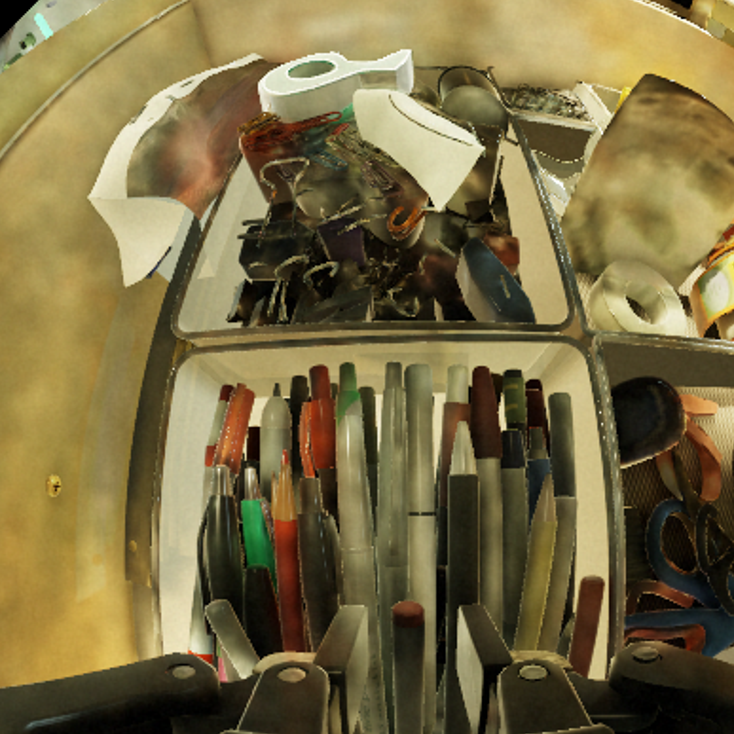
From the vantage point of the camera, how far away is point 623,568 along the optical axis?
0.084 meters

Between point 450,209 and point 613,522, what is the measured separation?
6.54 inches

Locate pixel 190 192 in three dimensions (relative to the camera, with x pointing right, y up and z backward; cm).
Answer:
(-7.6, 7.5, -13.9)

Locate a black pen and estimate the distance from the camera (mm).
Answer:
(459, 535), 101 mm

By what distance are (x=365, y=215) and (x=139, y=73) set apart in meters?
0.157

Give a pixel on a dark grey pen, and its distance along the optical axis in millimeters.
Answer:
[412,666], 75 millimeters

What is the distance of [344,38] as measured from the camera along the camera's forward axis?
19.6cm

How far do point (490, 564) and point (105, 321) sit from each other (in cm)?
19.0

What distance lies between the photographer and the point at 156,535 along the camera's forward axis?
10.5 cm

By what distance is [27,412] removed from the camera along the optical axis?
102 millimetres

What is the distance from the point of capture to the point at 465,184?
16.7cm

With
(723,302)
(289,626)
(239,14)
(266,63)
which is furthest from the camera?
(266,63)

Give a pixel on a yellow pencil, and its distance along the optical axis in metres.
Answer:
(532, 617), 0.090 metres

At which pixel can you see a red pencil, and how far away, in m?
(281, 518), 0.104 m

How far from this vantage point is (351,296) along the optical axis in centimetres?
15.4

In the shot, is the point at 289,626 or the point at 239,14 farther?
the point at 239,14

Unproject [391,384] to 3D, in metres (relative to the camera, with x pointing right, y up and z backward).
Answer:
(0.008, -0.006, -0.125)

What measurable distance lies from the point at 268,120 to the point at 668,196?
0.670 ft

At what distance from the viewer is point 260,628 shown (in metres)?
0.093

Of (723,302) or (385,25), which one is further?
(385,25)

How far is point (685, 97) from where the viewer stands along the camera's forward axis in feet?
0.244
